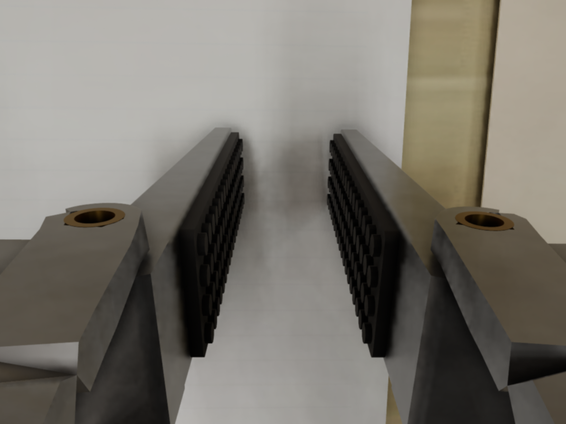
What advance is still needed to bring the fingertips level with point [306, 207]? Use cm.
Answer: 1.4 cm
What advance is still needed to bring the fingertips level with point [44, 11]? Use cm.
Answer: 2.5 cm
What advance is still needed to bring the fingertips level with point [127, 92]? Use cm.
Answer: 2.1 cm
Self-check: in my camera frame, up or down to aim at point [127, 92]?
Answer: up
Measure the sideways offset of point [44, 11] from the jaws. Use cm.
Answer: left 6.6 cm
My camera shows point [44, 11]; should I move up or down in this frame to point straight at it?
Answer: up
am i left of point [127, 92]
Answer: no
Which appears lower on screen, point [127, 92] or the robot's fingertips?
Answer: the robot's fingertips
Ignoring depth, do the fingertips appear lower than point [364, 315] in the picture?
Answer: no
